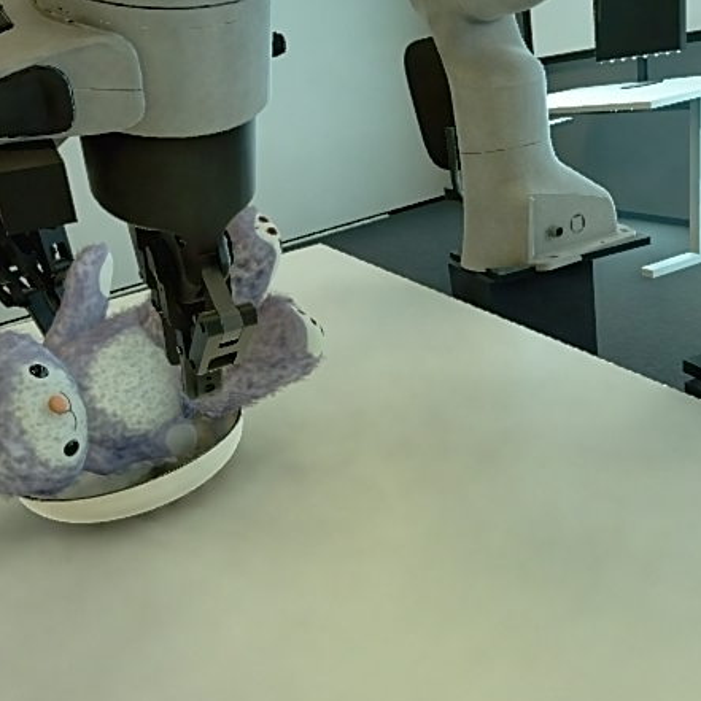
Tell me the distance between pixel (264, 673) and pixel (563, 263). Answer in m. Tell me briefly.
Roughly 0.648m in a straight line.

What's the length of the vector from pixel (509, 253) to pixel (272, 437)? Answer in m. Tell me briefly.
~0.423m

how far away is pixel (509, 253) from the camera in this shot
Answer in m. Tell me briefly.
Pixel (509, 253) sits about 0.865m away.

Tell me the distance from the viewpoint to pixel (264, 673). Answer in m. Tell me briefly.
Somewhere near 0.341m.

